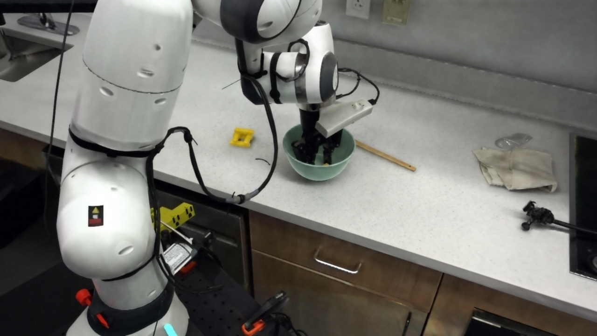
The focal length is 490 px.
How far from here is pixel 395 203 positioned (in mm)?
1108

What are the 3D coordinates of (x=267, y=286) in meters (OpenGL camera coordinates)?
(-0.084, -0.321, -1.337)

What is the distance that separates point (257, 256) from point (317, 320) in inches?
10.09

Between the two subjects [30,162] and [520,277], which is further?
[30,162]

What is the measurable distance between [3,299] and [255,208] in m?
0.54

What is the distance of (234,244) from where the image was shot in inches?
48.61

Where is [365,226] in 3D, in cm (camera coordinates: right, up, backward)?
(14.3, -12.5, -105.5)

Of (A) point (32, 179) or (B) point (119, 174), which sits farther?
(A) point (32, 179)

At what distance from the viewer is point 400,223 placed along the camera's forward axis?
106.4 centimetres

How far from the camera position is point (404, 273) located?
108.5 cm

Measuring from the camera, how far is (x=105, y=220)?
1.855 ft

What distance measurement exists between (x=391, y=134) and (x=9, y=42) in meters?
1.40

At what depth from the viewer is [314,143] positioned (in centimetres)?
109.8

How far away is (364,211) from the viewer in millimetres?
1089

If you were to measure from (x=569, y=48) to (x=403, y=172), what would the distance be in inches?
21.31

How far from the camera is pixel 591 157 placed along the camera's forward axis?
1.24m

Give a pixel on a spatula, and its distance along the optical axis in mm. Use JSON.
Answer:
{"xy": [384, 155], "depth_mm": 1223}

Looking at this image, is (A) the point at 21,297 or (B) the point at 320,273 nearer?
(A) the point at 21,297

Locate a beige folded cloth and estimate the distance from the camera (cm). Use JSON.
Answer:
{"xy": [518, 163], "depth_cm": 119.6}
